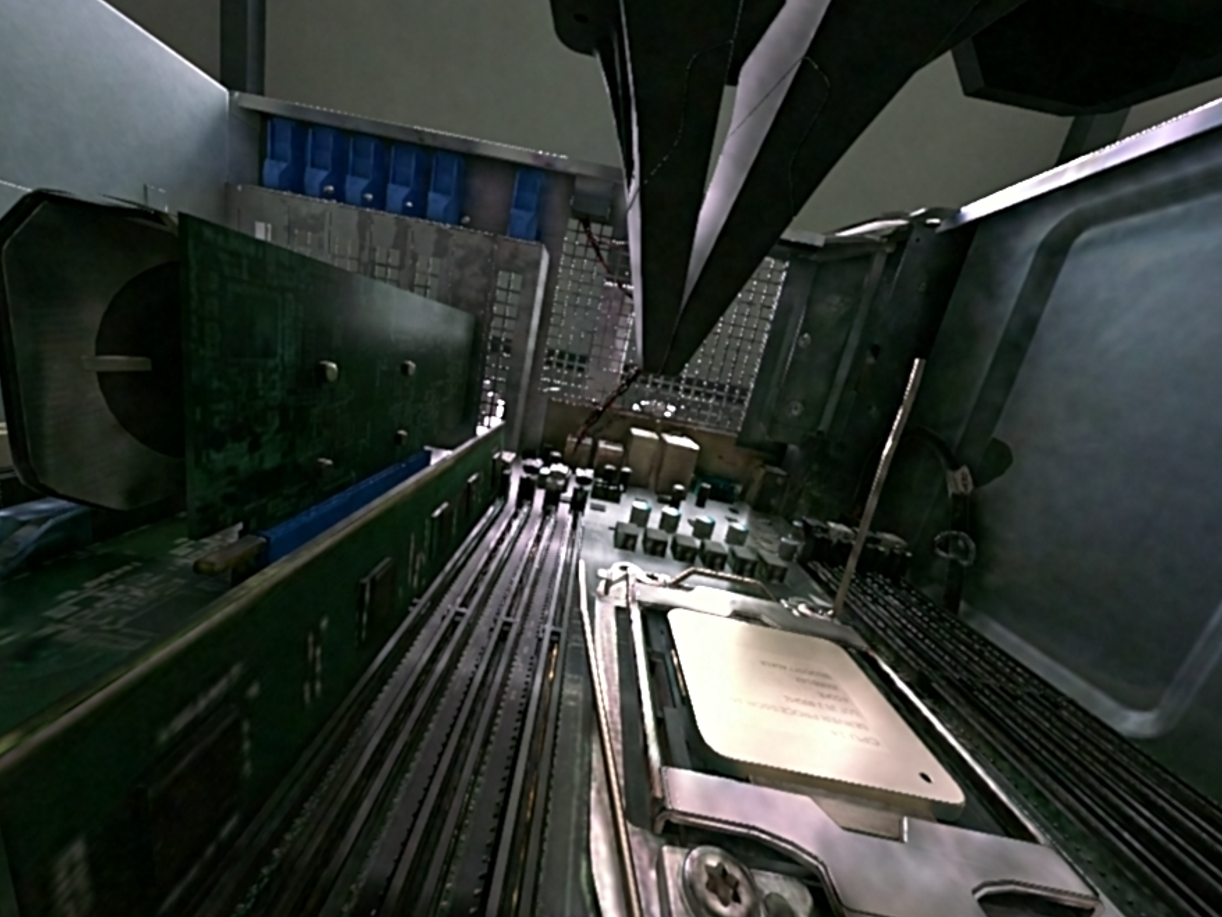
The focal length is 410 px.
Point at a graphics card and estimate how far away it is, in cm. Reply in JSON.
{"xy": [203, 408], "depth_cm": 7.2}
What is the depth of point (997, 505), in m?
0.146
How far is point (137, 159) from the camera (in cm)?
16.2
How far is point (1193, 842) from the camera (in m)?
0.070
